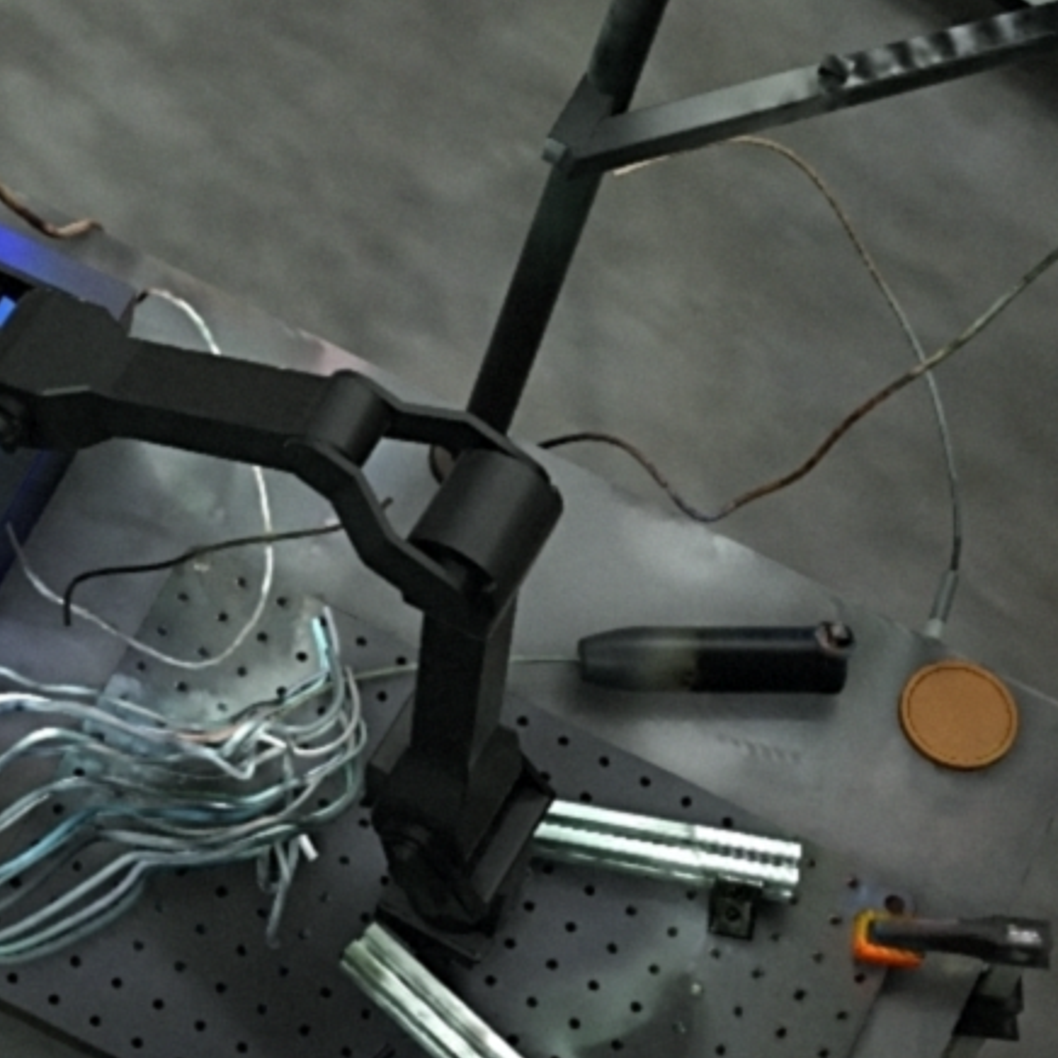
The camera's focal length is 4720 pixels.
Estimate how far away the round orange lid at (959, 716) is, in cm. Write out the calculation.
True size ~ 6.8 cm
Opposite edges: (907, 682), (1009, 749)
Size in the image = sqrt((1009 - 907)**2 + (749 - 682)**2) = 122 px
Distance = focal length * true size / size in the image = 4720 * 6.8 / 122 = 263.1 cm
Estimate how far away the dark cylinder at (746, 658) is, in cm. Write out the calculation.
True size ~ 15.2 cm
Opposite edges: (580, 658), (848, 658)
Size in the image = 848 - 580 = 268 px
Distance = focal length * true size / size in the image = 4720 * 15.2 / 268 = 267.7 cm
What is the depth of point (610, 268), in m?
3.850
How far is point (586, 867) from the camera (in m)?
2.612
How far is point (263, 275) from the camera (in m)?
3.830
